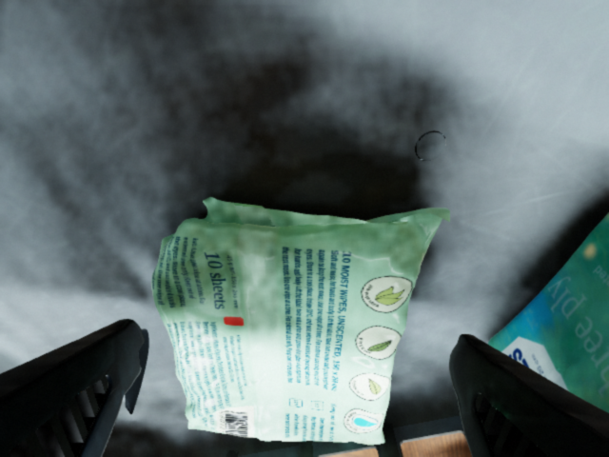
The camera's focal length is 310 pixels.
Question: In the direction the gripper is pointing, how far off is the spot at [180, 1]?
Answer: approximately 0.006 m

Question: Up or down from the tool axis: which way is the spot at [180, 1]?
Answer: up

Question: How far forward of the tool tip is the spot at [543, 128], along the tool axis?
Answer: approximately 0.013 m

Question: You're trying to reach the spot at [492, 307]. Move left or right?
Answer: right

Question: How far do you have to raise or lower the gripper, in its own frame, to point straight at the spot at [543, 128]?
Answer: 0.060 m up

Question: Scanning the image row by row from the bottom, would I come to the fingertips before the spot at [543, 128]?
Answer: yes

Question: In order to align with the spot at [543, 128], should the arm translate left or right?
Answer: right

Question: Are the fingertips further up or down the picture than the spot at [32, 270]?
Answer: down

